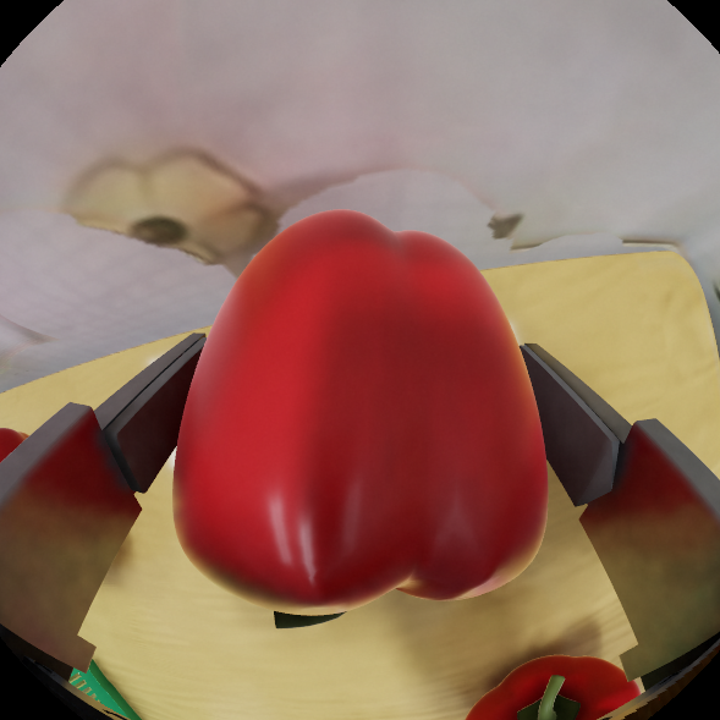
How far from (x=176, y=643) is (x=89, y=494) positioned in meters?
0.142

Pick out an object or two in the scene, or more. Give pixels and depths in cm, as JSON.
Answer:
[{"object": "red pepper", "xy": [406, 422], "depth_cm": 3.2}]

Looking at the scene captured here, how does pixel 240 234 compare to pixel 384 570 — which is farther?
pixel 240 234

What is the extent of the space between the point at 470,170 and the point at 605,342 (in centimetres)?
9.5

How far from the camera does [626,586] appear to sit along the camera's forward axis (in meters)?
0.029

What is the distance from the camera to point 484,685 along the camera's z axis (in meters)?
0.089

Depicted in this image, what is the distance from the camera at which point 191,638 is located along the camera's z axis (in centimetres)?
9.5

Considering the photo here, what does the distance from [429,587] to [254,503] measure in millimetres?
23

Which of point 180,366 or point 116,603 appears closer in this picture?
point 180,366

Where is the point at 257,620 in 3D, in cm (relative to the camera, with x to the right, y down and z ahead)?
(-4.3, 10.8, 9.7)

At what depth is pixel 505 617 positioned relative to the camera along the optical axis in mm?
95

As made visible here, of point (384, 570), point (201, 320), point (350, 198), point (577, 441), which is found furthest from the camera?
point (201, 320)

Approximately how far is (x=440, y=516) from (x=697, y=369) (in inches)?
7.62

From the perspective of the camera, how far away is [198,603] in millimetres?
98

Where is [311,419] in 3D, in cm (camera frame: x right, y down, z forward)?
(-0.5, 0.6, 3.0)

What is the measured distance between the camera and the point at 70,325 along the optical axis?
9.6 cm

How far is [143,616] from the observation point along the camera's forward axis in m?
0.096

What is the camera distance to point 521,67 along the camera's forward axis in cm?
3.7
